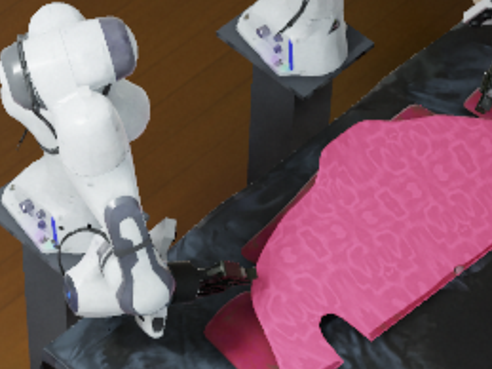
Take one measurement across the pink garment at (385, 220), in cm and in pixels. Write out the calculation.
Real span: about 34.3 cm
Edges: (327, 144), (438, 290)
Span in pixels = sqrt((438 - 327)^2 + (290 - 144)^2) = 183 px
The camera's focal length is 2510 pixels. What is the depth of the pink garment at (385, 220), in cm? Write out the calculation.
Depth = focal length * real span / span in pixels = 2510 * 34.3 / 183 = 470.5 cm
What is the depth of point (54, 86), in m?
3.91
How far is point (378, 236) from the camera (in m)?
4.54
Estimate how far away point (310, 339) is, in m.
4.40
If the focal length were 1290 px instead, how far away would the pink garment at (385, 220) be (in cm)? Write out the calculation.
Depth = focal length * real span / span in pixels = 1290 * 34.3 / 183 = 241.8 cm
